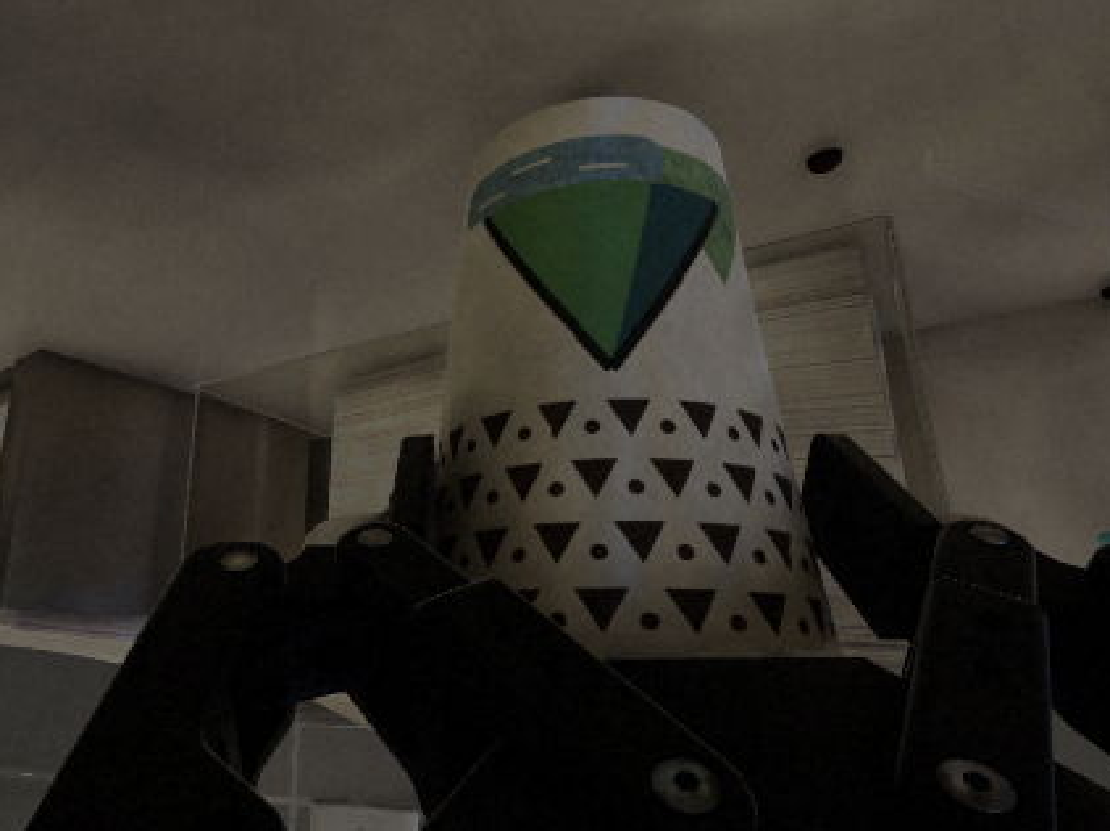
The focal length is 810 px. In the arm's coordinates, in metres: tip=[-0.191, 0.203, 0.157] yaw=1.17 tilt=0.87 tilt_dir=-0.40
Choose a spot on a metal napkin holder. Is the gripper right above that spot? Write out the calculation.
Metal napkin holder: pixel (88, 527)
Going straight down, the gripper lands at: (593, 196)
Offset right in the picture ≈ -0.194 m
Offset up in the picture ≈ -0.185 m
Picture right, in the arm's axes = (cos(yaw), sin(yaw)) = (cos(1.17), sin(1.17)) = (0.390, 0.921)
Picture up, in the arm's axes = (-sin(yaw), cos(yaw)) = (-0.921, 0.390)
Move = offset right × picture right + offset up × picture up = -0.194 × (0.390, 0.921) + (-0.185) × (-0.921, 0.390) = (0.095, -0.251) m
New position = tip + move = (-0.191, 0.203) + (0.095, -0.251) = (-0.096, -0.048) m
Distance to move = √(0.095² + (-0.251)²) = 0.268 m
Lined up (within 0.02 m)? 0.268 ≥ 0.02, so no
